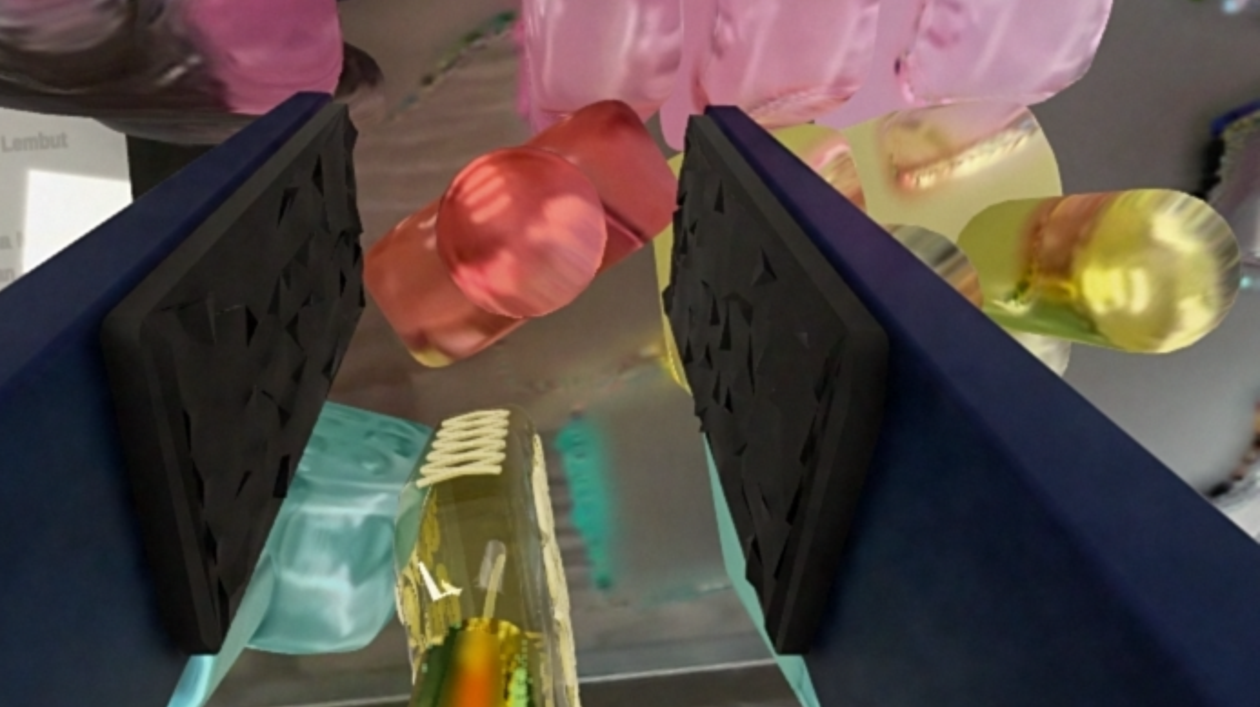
I'd like to know the width of the red perfume bottle at pixel (568, 197). Give it in cm. 2.1cm
Farther one, the red perfume bottle at pixel (568, 197) or the yellow glass perfume bottle at pixel (470, 527)? the yellow glass perfume bottle
The red perfume bottle at pixel (568, 197): how long in cm? 5.5cm
Can you tell how far the gold cylinder at pixel (491, 671) is from the camera in cm? 11.5cm
How far from the yellow glass perfume bottle at pixel (470, 527) is the gold cylinder at pixel (491, 671) in cm? 2.5cm
